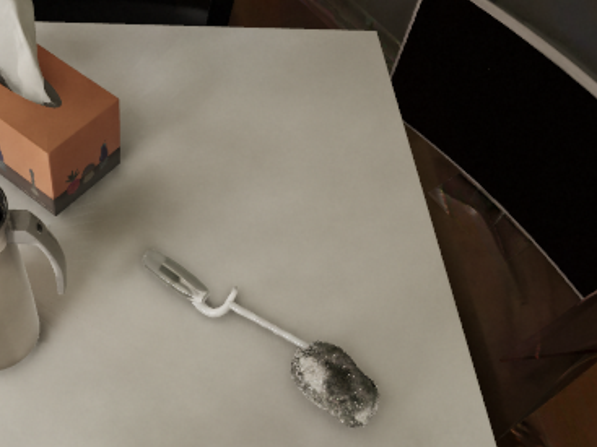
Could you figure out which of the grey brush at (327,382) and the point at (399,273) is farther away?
the point at (399,273)
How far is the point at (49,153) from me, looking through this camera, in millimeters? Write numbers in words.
eight hundred twenty-five millimetres
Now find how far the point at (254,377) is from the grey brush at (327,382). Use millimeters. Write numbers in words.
eighty-eight millimetres
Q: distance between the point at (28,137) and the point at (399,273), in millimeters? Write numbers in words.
four hundred seventy-two millimetres
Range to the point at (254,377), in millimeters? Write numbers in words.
eight hundred forty-seven millimetres
